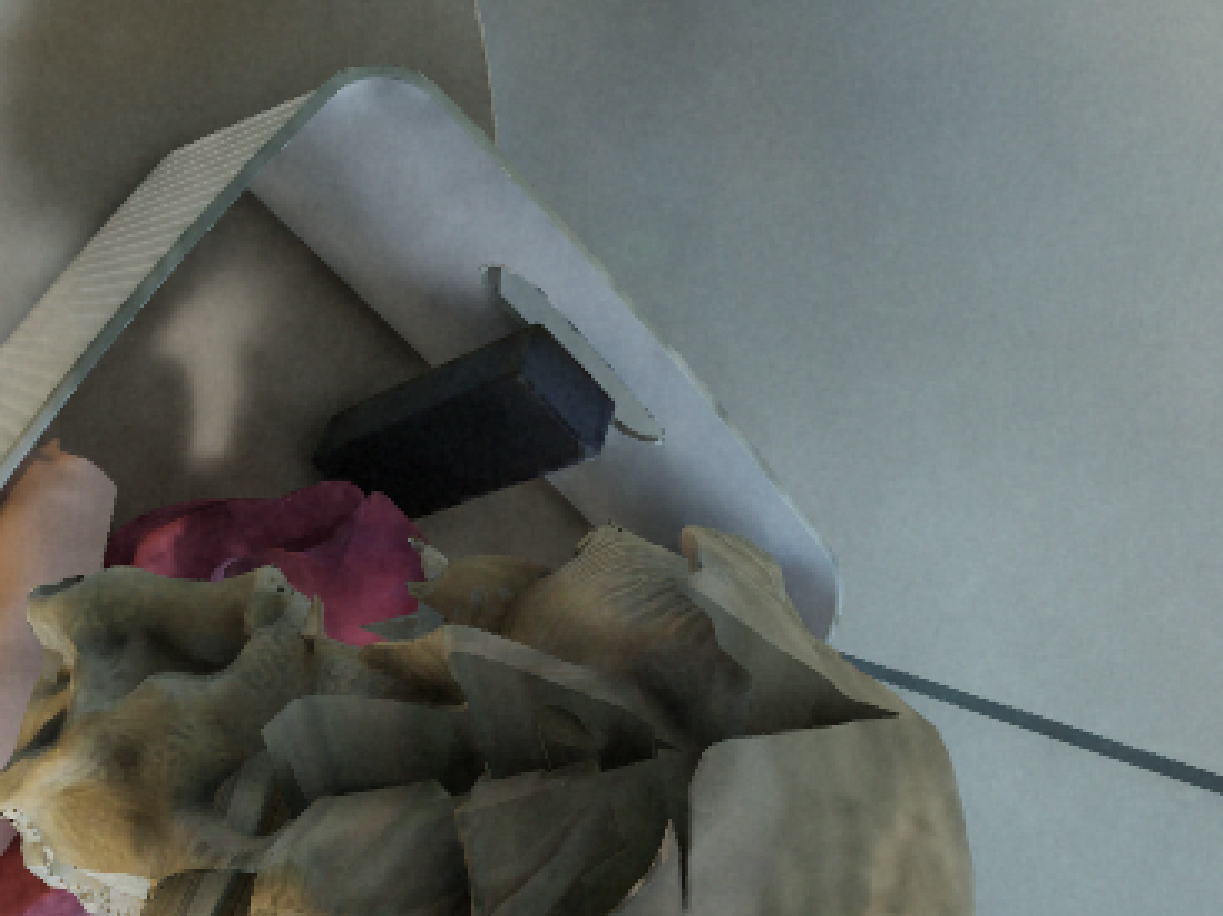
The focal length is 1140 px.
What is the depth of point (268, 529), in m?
0.403
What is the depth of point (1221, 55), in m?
0.404
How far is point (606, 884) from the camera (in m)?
0.164
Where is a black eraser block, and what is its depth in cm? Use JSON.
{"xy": [532, 429], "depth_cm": 41.7}
